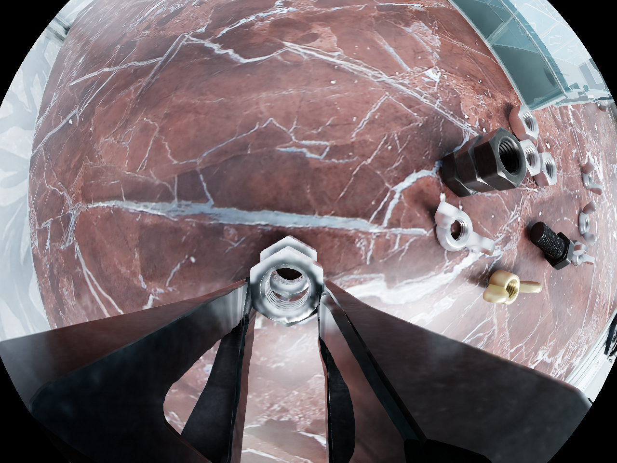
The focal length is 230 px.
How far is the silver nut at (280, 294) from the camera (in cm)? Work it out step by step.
Actual size ≈ 2.4 cm
Edges: (268, 318), (303, 254)
Size in the image = sqrt((303 - 268)^2 + (318 - 254)^2) = 73 px
Distance = focal length * actual size / size in the image = 230 * 2.4 / 73 = 7.6 cm
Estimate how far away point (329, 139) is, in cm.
10.4
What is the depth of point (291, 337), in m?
0.106
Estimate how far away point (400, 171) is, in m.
0.104
